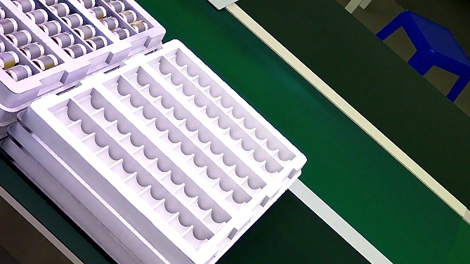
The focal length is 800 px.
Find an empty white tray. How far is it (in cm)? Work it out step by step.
Pixel: (185, 165)
Endpoints: (94, 75), (251, 225)
Size in pixels = sqrt((251 - 94)^2 + (225 - 75)^2) = 217 px
Actual size: about 26.7 cm
Depth = focal length * actual size / size in pixels = 800 * 26.7 / 217 = 98.4 cm
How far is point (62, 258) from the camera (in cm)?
186.1
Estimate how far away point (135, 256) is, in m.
0.873
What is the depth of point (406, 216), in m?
1.351
